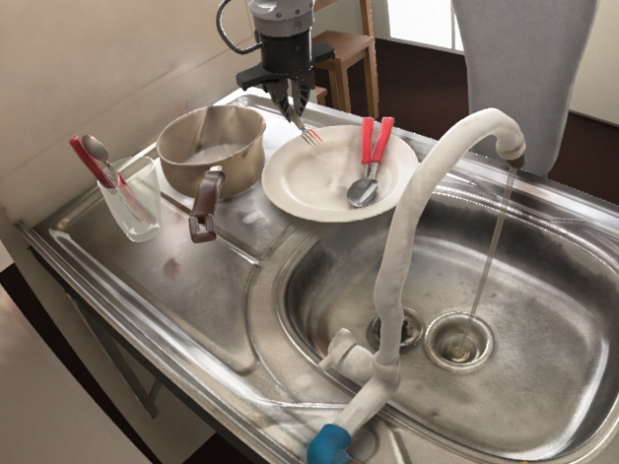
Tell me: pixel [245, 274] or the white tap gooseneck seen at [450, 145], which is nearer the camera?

the white tap gooseneck seen at [450, 145]

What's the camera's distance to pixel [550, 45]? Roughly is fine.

61 cm

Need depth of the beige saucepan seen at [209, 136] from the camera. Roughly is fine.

87 cm

